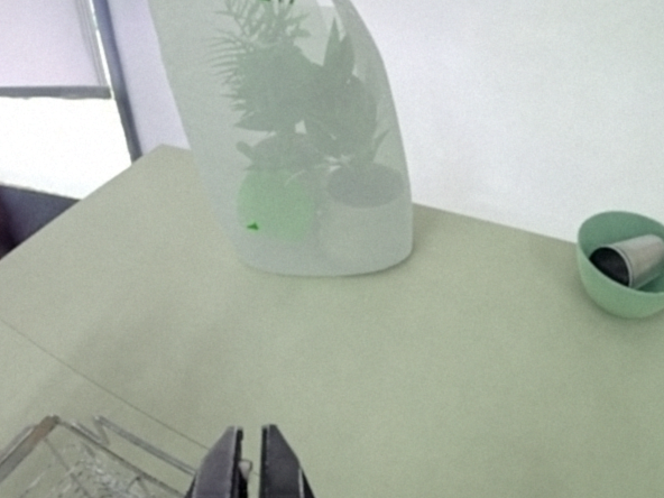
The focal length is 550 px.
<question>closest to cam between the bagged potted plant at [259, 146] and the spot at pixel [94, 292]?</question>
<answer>The bagged potted plant at [259, 146].</answer>
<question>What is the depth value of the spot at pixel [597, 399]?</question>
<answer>44.5 centimetres.</answer>
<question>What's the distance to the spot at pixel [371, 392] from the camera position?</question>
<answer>47.0 centimetres.</answer>
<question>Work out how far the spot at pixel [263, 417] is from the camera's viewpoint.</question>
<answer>45.1 centimetres.</answer>
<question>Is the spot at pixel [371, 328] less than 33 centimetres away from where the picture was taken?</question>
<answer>No.</answer>
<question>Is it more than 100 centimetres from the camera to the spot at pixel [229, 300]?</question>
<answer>No.</answer>
